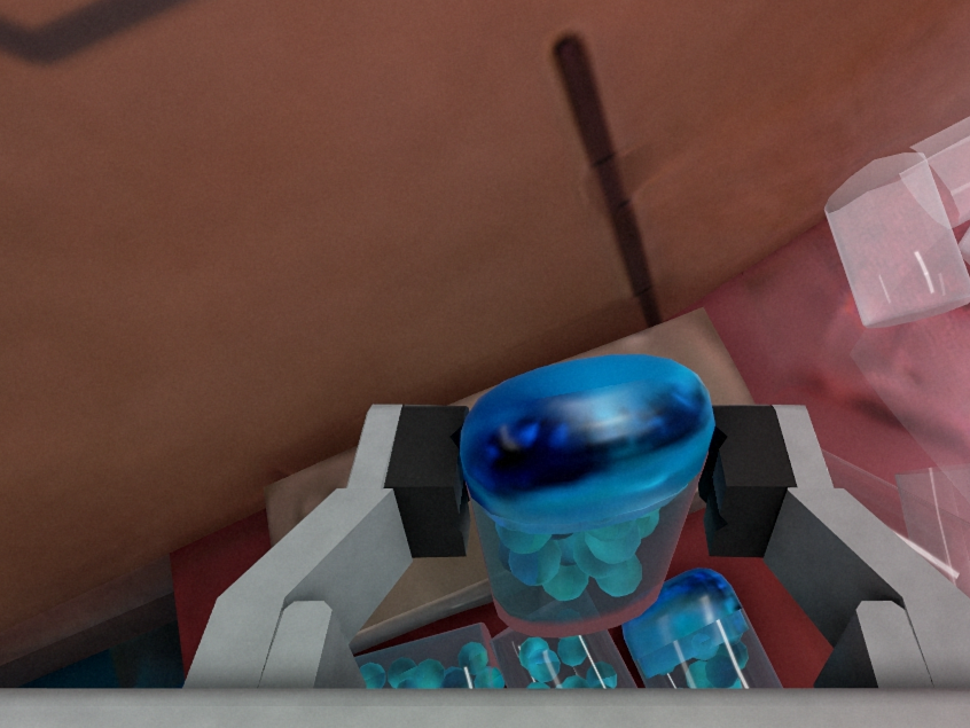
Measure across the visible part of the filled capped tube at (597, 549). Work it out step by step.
True size ~ 3.3 cm
Edge pixels: (485, 566), (678, 538)
Size in pixels = sqrt((678 - 485)**2 + (566 - 538)**2) = 195 px
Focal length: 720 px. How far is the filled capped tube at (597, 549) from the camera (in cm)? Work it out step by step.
Distance from the camera = focal length * true size / size in pixels = 720 * 3.3 / 195 = 12.2 cm
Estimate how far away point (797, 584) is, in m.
0.102
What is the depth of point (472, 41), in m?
0.142
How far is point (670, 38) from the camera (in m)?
0.161
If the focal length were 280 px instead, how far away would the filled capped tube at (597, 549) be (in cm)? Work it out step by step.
Distance from the camera = focal length * true size / size in pixels = 280 * 3.3 / 195 = 4.7 cm
